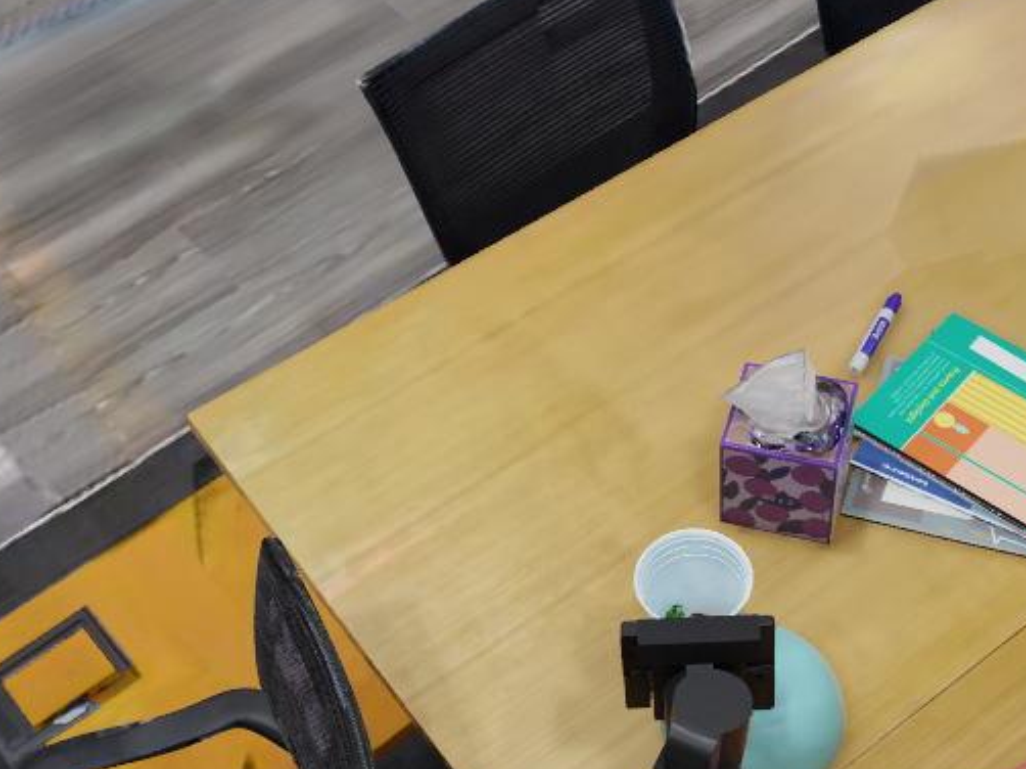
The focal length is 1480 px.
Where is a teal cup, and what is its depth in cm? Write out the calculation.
Location: (702, 569)
Edge pixels: (634, 573), (752, 573)
Apparent span = 752 - 634 = 118 px
Actual span ≈ 9.6 cm
Distance = focal length * actual span / apparent span = 1480 * 9.6 / 118 = 120.4 cm
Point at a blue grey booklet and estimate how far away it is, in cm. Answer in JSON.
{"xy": [869, 457], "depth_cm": 153.0}
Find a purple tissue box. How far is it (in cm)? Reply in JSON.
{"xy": [787, 481], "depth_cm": 141.5}
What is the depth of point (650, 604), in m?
1.246
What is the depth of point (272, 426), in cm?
159.9
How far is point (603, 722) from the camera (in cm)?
136.8
